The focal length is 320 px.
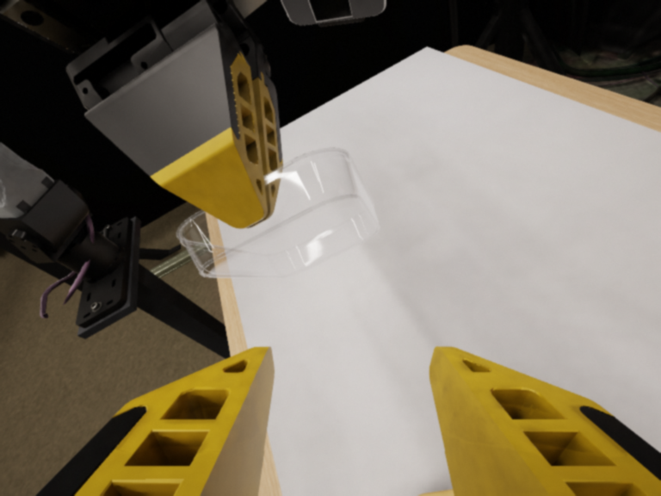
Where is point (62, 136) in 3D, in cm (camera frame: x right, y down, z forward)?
(-94.4, -39.2, 112.0)

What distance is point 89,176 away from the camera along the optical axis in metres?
1.247

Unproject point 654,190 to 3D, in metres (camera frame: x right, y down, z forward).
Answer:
(0.309, -0.055, 0.304)

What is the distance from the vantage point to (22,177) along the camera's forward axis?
35.3 cm

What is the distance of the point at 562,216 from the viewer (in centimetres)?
31.9

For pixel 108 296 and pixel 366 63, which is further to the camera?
pixel 366 63

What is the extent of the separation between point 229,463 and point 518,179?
15.76 inches

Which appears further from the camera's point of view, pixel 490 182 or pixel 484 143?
pixel 484 143

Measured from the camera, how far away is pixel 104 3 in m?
0.104

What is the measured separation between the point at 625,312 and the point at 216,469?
32.2 cm

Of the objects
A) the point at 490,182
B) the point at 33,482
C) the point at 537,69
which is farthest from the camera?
the point at 33,482

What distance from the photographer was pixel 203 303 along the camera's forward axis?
1254mm

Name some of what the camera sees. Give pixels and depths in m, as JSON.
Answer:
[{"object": "clear plastic container", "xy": [313, 201], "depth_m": 0.133}]

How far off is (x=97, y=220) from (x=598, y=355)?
1.685m

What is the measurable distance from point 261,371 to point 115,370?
56.22 inches

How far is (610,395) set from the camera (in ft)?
0.739

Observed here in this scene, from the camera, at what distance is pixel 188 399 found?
74 mm

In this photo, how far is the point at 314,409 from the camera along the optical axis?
0.286 metres
